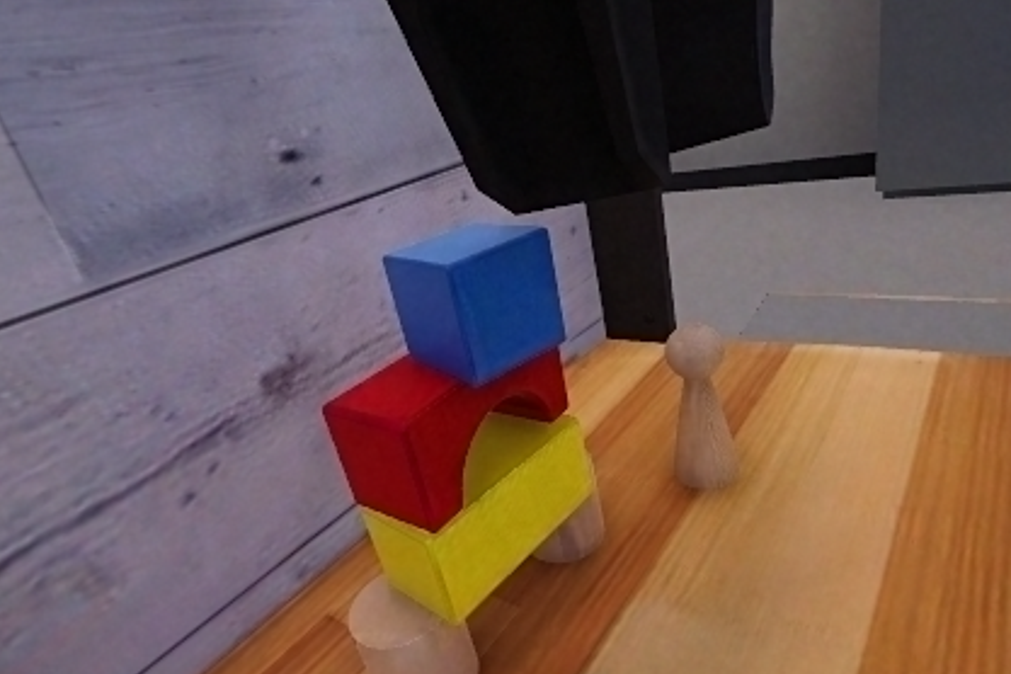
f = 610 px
Input: The yellow block at x=517, y=515 is how far from the camera?
Output: Around 0.162 metres.
Input: open gripper how much for the blue cube?
Output: Around 0.041 metres.
